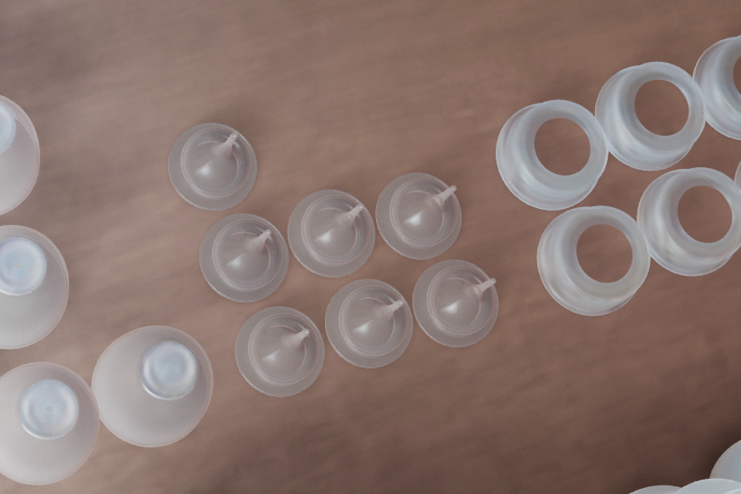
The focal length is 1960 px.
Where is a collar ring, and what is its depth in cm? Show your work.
Pixel: (682, 252)
Edge pixels: (688, 169), (688, 275)
Size in the image = 275 − 169 = 106 px
True size ≈ 4.4 cm
Distance from the camera = focal length × true size ÷ size in the image = 1960 × 4.4 ÷ 106 = 81.4 cm
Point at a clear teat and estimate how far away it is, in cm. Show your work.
Pixel: (323, 233)
Edge pixels: (287, 233), (375, 233)
Size in the image = 375 − 287 = 88 px
True size ≈ 3.5 cm
Distance from the camera = focal length × true size ÷ size in the image = 1960 × 3.5 ÷ 88 = 78.0 cm
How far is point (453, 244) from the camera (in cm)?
77.9
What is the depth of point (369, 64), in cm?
78.7
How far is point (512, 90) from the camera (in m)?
0.798
